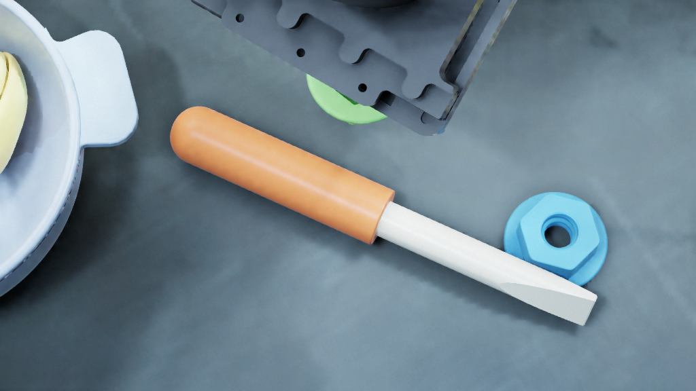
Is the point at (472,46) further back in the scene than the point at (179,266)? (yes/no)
No.
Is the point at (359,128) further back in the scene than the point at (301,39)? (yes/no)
Yes.
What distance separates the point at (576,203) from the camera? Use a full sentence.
Along the camera's viewing axis, the point at (576,203) is 62.8 centimetres out.
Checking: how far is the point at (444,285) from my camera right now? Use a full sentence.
The point at (444,285) lies at roughly 63.4 centimetres from the camera.
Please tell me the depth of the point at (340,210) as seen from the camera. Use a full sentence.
Measured from the camera, the point at (340,210) is 62.2 centimetres away.
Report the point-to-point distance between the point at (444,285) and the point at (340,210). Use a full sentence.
Measured in 3D, the distance from the point at (444,285) to the point at (340,210) is 4.5 centimetres.
